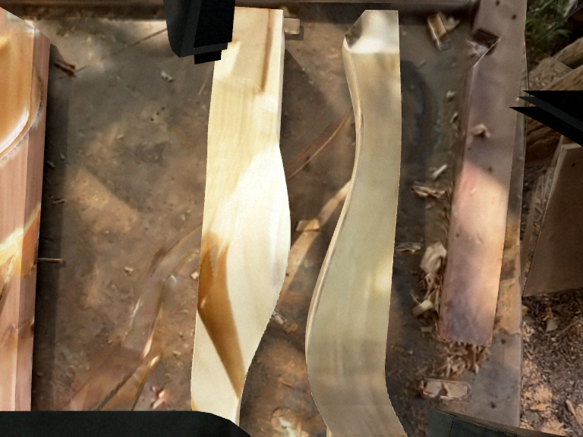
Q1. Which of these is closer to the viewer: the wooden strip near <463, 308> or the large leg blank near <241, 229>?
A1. the large leg blank

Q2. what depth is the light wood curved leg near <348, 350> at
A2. about 26.4 cm

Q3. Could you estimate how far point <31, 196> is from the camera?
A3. about 32.4 cm

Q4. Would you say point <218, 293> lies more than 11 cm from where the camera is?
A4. yes

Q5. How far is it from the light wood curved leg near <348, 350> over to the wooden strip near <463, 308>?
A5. about 11.5 cm

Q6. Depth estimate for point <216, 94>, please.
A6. about 28.5 cm

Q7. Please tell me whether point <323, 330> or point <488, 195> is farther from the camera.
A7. point <488, 195>

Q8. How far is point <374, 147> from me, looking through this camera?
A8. about 30.9 cm

